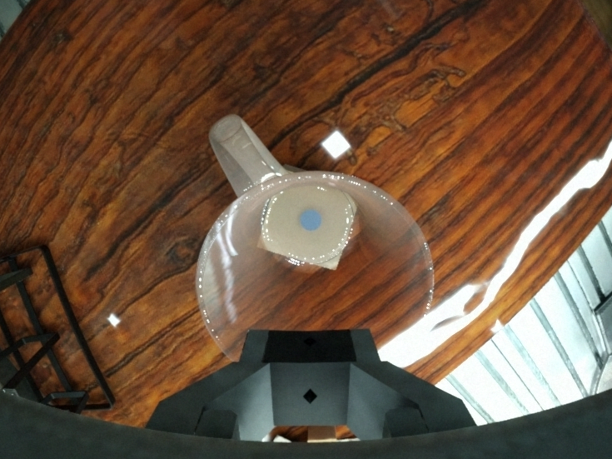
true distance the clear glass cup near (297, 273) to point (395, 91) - 174 millimeters
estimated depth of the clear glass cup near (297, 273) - 256 millimeters
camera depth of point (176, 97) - 297 millimeters
